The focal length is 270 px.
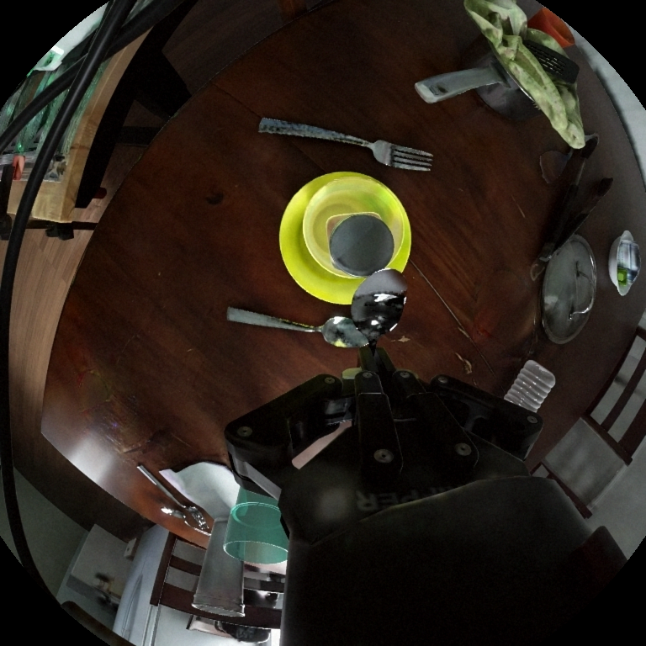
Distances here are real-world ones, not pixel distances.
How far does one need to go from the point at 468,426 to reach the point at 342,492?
0.074 metres

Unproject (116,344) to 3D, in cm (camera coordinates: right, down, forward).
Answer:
(-27.8, 2.9, 28.3)

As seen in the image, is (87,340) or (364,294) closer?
(364,294)

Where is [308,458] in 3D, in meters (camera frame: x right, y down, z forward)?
(-0.022, 0.202, 0.363)

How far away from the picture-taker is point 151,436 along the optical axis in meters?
0.334

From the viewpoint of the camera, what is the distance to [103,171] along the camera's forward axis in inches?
10.18

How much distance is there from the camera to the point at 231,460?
0.280ft

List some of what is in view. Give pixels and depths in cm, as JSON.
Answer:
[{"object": "tall cup", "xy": [224, 587], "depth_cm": 25.7}, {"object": "steel pot", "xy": [492, 77], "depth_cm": 15.1}, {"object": "silver pot lid", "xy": [567, 294], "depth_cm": 30.6}, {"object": "silver spoon", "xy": [338, 332], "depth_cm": 30.0}]

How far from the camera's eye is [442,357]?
1.072 feet

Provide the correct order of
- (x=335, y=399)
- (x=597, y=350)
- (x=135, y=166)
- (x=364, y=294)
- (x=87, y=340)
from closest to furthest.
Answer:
1. (x=335, y=399)
2. (x=364, y=294)
3. (x=135, y=166)
4. (x=87, y=340)
5. (x=597, y=350)

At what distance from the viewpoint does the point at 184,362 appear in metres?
0.299

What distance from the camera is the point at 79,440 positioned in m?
0.333

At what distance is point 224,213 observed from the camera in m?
0.250

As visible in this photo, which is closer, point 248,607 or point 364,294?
point 364,294

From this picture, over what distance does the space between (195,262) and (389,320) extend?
8.59 inches

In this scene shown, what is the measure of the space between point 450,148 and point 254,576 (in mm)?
1955

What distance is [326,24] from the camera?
0.579ft

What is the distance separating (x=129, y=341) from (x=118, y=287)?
0.073 metres
